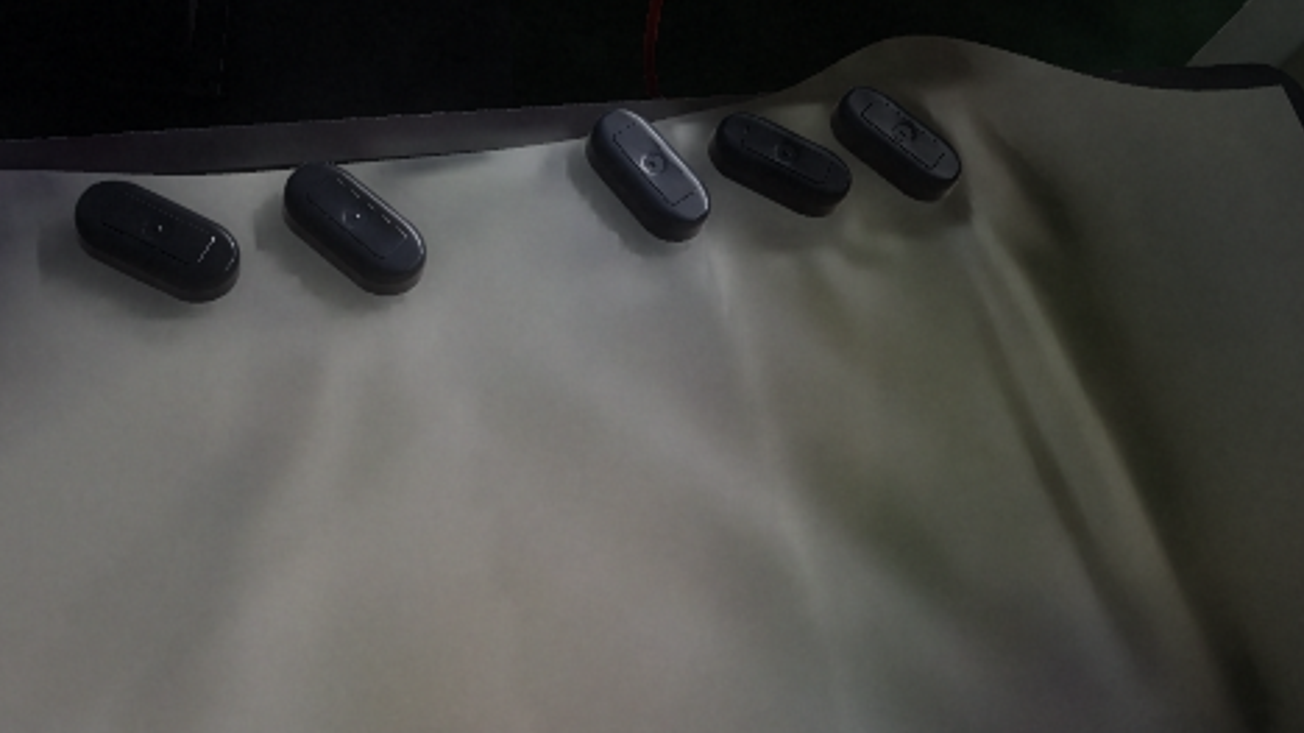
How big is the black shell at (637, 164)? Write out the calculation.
Real span ≈ 5.7 cm
Opposite edges: (598, 120), (699, 233)
Span in pixels = √((699 − 598)² + (233 − 120)²) = 152 px
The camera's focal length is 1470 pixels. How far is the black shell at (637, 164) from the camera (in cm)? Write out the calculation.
Distance = focal length × real span ÷ span in pixels = 1470 × 5.7 ÷ 152 = 55.1 cm
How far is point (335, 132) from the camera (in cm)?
53.7
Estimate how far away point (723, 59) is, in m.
1.295
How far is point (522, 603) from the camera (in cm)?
46.9
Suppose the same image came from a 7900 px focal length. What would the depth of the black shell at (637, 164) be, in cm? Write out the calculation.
Distance = focal length × real span ÷ span in pixels = 7900 × 5.7 ÷ 152 = 296.2 cm
